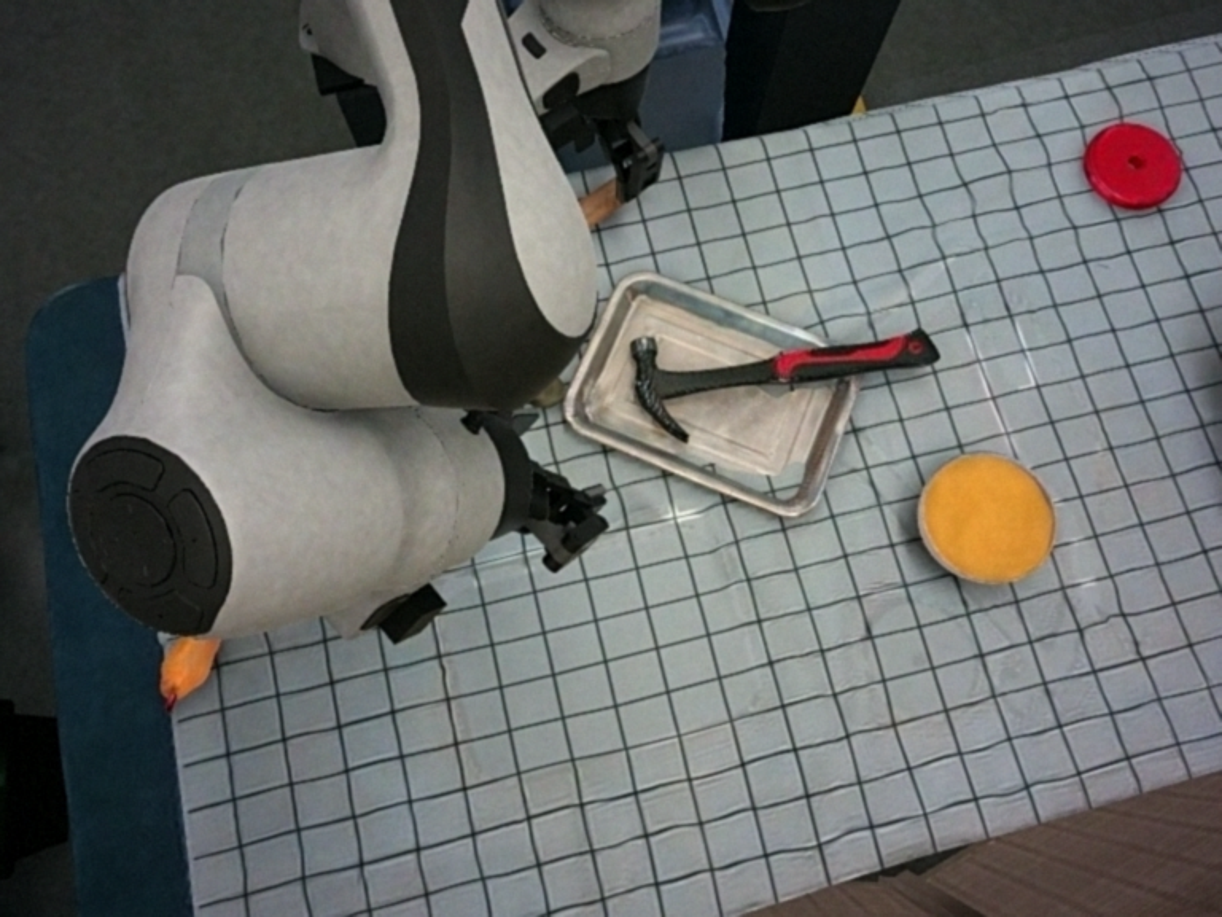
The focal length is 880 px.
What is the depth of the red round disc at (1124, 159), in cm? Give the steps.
Actual size ≈ 9.6 cm
Opposite edges: (1098, 133), (1165, 200)
Apparent size = sqrt((1165 - 1098)^2 + (200 - 133)^2) = 95 px
Depth = focal length * actual size / apparent size = 880 * 9.6 / 95 = 88.9 cm
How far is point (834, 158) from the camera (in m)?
0.91
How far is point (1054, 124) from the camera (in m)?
0.92
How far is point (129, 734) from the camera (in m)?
0.75
